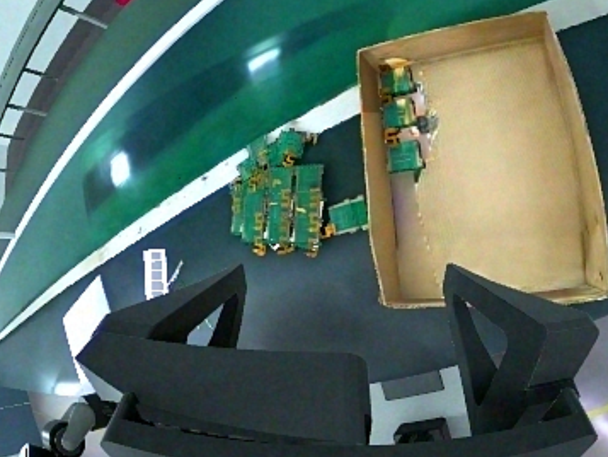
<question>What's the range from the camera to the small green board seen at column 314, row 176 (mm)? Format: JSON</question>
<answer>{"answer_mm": 552}</answer>
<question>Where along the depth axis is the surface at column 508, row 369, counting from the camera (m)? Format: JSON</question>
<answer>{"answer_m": 0.086}</answer>
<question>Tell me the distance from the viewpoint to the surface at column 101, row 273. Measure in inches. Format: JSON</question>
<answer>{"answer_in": 37.9}</answer>
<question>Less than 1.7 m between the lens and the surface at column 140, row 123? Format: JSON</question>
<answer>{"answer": true}</answer>
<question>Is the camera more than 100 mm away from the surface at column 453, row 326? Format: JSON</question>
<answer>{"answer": true}</answer>
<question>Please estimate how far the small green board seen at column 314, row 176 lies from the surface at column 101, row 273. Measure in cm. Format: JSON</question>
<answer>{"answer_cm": 79.2}</answer>
